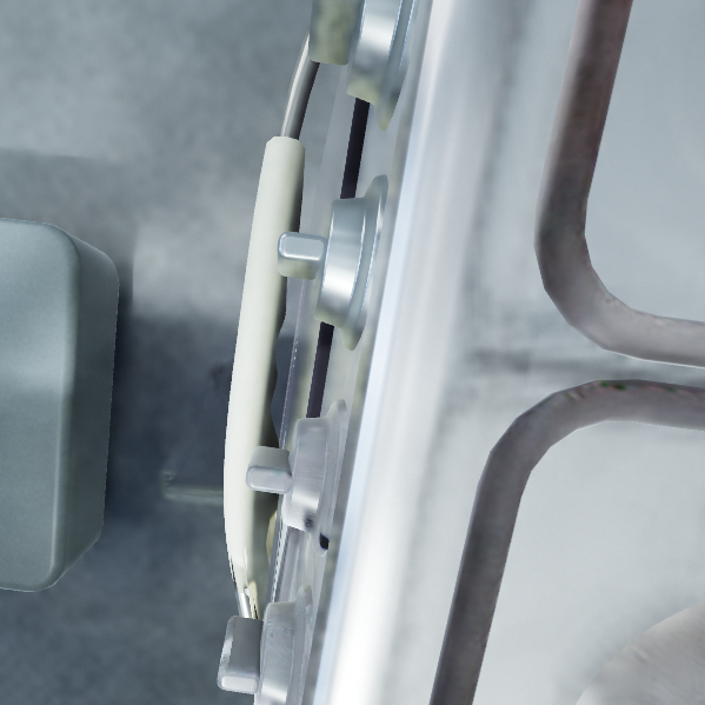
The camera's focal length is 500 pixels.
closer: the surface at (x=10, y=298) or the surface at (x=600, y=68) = surface at (x=600, y=68)
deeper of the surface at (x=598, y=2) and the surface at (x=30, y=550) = surface at (x=30, y=550)
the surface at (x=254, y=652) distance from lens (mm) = 157
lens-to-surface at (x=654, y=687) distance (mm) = 135
